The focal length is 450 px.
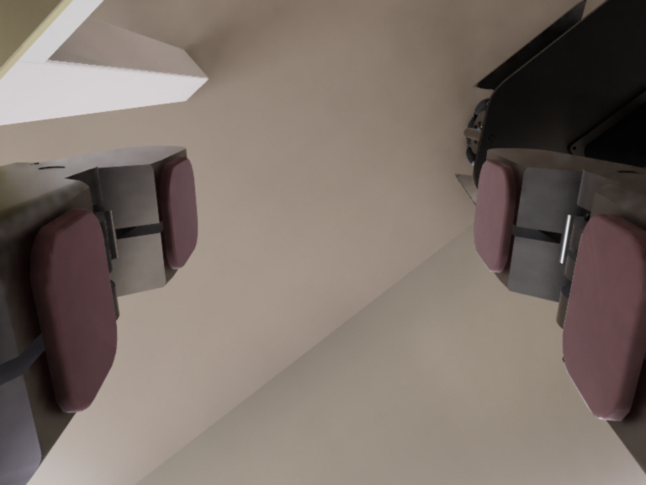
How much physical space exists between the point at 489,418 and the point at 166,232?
1.459 metres

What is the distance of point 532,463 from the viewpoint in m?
1.429

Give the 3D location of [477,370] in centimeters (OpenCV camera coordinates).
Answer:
(44.9, 37.3, 130.3)

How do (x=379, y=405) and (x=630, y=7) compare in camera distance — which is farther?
(x=379, y=405)

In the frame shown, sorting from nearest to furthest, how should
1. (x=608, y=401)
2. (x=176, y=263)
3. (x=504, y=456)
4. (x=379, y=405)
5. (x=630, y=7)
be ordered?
1. (x=608, y=401)
2. (x=176, y=263)
3. (x=630, y=7)
4. (x=379, y=405)
5. (x=504, y=456)

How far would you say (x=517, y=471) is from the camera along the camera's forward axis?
4.711 feet

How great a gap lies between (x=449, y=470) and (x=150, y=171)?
156.6 cm

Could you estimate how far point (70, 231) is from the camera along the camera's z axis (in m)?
0.066

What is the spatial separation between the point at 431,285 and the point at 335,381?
39.4 cm

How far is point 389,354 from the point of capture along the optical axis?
126.8 cm

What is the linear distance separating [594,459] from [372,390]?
78.7 centimetres

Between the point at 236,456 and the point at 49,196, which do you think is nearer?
the point at 49,196

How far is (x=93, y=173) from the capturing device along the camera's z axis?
9.5 centimetres

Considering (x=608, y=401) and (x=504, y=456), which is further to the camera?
(x=504, y=456)

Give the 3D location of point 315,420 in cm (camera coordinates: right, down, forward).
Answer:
(-2.4, 52.8, 132.7)

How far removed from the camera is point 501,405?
1348 mm

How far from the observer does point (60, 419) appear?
0.217 feet

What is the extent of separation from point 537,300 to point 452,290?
0.245m

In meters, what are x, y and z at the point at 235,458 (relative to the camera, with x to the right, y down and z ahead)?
(-0.264, 0.654, 1.356)

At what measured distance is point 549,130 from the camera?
828 millimetres

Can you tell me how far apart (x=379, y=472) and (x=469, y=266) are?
72.4 cm

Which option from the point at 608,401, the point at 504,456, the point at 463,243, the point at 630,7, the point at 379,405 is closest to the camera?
the point at 608,401

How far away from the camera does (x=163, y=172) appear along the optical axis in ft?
0.386
